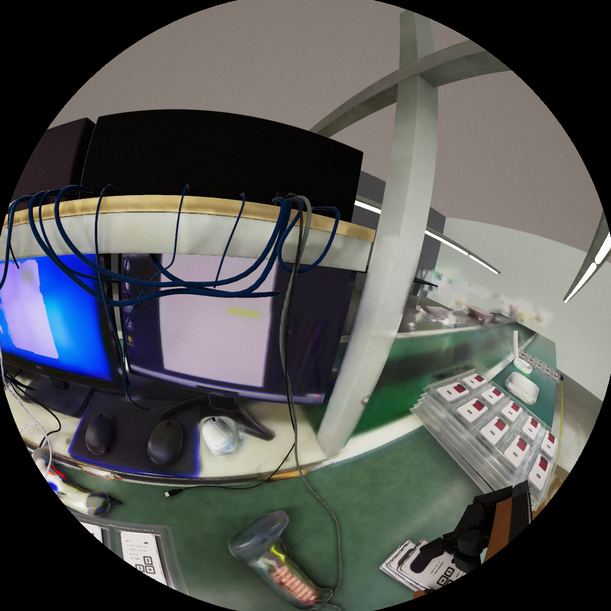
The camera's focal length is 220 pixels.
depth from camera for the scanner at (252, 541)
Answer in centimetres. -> That's 15.2 cm.
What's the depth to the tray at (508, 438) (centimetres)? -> About 30.6 cm.
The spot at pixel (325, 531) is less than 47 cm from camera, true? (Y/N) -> Y
